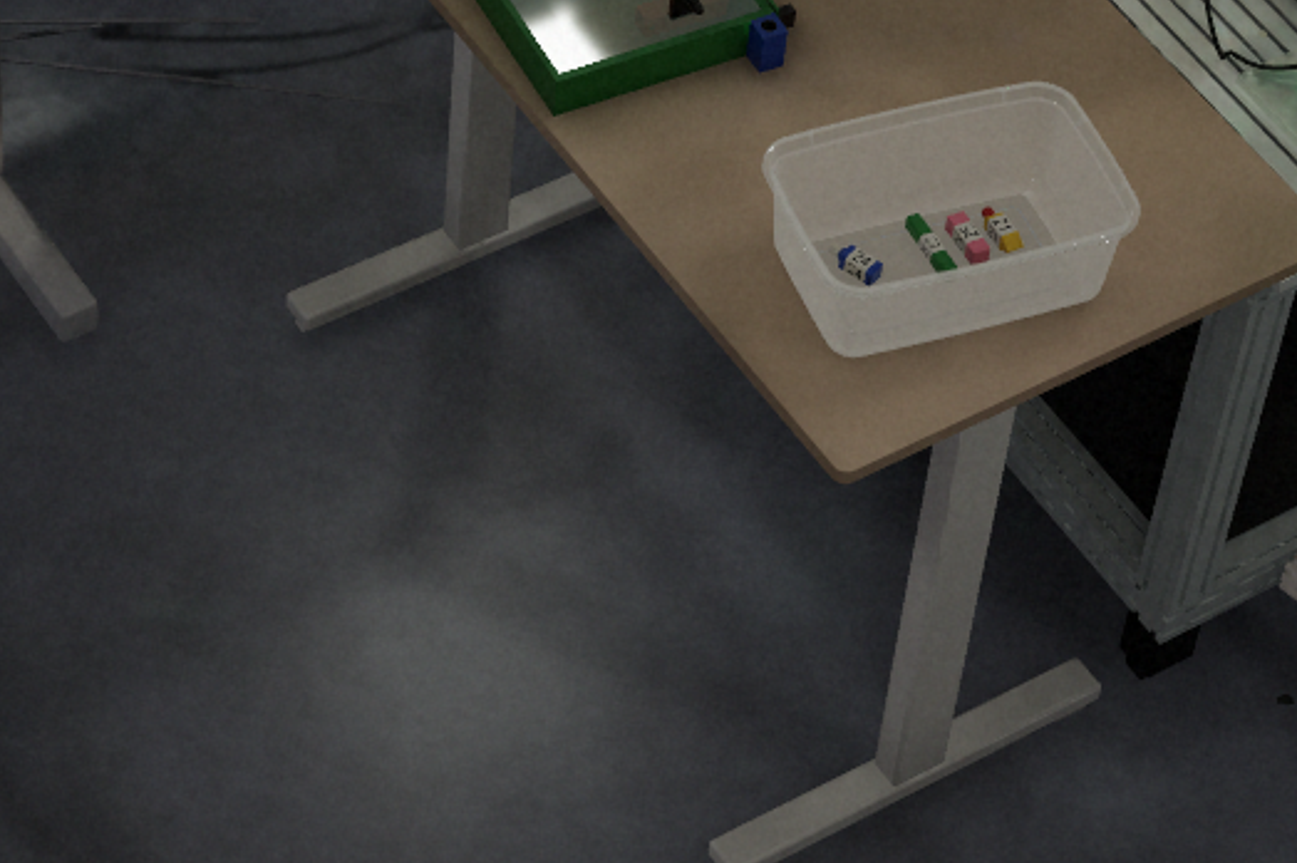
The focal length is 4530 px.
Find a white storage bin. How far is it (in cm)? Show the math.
Location: (854, 199)
Edges: (781, 257), (1123, 172)
Span in the image = √((1123 - 781)² + (257 - 172)²) = 352 px
Actual span ≈ 33.4 cm
Distance = focal length · actual span / span in the image = 4530 · 33.4 / 352 = 429.8 cm
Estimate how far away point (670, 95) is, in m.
4.48
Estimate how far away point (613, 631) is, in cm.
513.0
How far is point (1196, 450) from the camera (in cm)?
484.6
